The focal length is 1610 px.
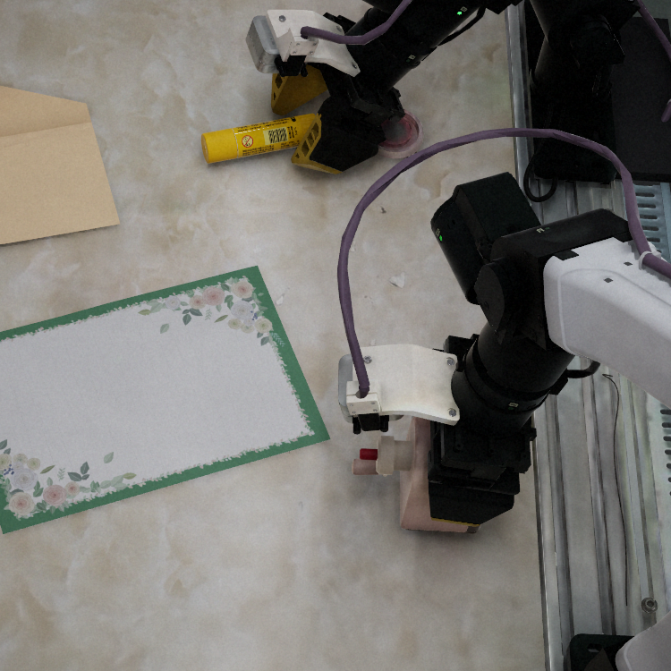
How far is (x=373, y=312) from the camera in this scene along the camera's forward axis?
4.155 feet

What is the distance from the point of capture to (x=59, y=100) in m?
1.34

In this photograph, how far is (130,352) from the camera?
48.24 inches

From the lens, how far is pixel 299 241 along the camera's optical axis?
4.259 ft

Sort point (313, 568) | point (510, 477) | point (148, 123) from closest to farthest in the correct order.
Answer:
point (510, 477) → point (313, 568) → point (148, 123)

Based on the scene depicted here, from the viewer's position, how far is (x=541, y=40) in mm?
1415

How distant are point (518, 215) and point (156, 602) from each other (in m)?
0.37

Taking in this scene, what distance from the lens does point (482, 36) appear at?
1.44m

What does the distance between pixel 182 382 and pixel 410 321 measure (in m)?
0.19

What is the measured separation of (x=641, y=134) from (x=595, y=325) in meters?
0.55

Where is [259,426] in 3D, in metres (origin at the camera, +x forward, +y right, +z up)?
(1.200, -0.057, -0.068)

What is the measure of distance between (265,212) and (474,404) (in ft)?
1.14

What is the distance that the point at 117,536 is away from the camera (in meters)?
1.14

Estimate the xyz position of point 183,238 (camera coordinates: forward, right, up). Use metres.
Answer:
(1.290, -0.121, 0.078)

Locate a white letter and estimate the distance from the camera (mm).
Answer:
[190, 386], 1214 mm

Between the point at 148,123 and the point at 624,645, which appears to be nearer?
the point at 624,645

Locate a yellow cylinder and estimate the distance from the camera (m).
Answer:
[223,140], 1.316 m

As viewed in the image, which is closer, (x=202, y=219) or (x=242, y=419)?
(x=242, y=419)

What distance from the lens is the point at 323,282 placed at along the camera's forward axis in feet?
4.19

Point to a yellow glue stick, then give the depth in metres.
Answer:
[278,134], 1.327 metres
